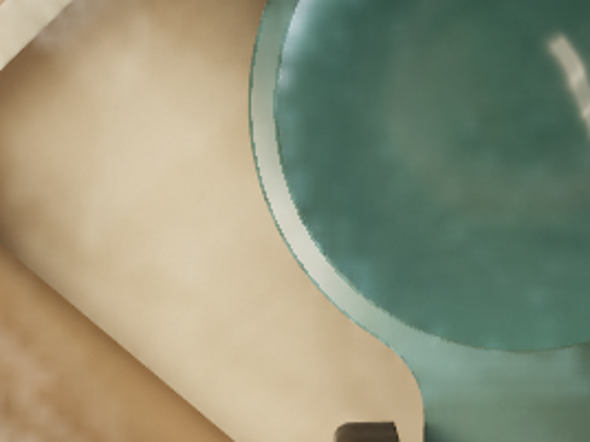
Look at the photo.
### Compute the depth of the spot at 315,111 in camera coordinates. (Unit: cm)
About 17.7cm.

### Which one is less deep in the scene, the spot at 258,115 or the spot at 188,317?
The spot at 258,115.

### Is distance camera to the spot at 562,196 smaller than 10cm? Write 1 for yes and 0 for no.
0

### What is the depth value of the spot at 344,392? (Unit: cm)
About 22.4cm.

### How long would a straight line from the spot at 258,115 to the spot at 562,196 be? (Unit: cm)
About 4.7cm.

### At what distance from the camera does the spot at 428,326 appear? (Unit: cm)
About 16.8cm.

